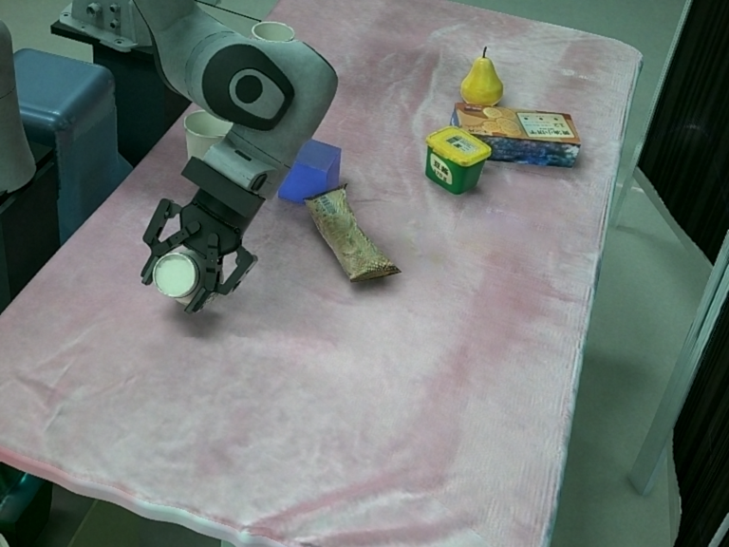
Distance between the yellow pear seen at (x=486, y=92) and the green tub seen at (x=452, y=171) please
=> 0.9 ft.
What's the distance from my viewpoint to the yellow pear seen at (x=486, y=92)?
=> 5.8 ft.
So how far away from us is point (x=165, y=420) in this picture?
=> 3.9 ft.
Can you tell how far the snack packet seen at (x=354, y=261) is from the camera?
=> 4.6 ft.
Given point (x=542, y=198) and point (x=178, y=506), return the one closer to the camera.
=> Point (x=178, y=506).
